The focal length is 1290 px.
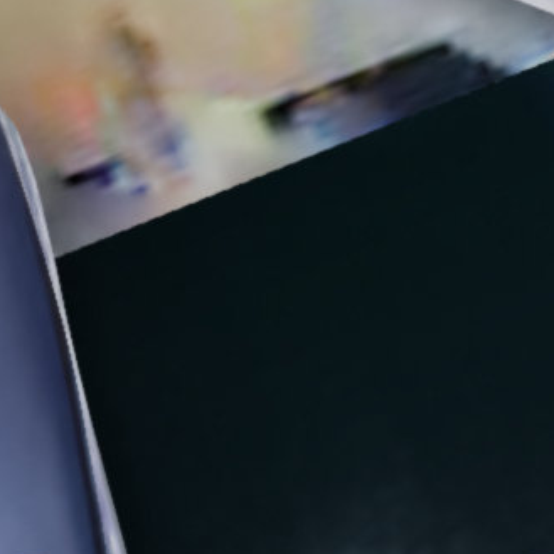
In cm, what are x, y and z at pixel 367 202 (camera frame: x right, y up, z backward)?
(2.4, 1.9, -33.5)

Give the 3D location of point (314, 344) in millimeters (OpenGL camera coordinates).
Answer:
(9, -17, -330)

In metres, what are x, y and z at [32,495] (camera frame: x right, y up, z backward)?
(-0.047, -0.042, -0.249)

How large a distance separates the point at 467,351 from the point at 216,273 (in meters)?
0.067

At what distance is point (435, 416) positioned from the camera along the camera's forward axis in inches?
12.79

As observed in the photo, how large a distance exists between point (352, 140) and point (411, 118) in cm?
1.7

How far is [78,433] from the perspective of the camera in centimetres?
26.2

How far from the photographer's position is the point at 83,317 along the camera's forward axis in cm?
33.4

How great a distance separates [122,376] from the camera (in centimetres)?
33.1

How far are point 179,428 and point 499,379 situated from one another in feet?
0.269

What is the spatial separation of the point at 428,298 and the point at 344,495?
5.5cm

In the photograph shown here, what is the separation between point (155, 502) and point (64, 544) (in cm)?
7.5

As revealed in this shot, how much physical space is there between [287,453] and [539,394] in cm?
6.6

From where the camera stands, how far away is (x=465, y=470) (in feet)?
1.056

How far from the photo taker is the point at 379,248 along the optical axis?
33.3 centimetres

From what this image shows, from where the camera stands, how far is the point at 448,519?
0.320 meters

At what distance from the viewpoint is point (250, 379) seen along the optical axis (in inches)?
12.95

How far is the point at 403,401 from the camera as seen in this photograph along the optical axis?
0.326m
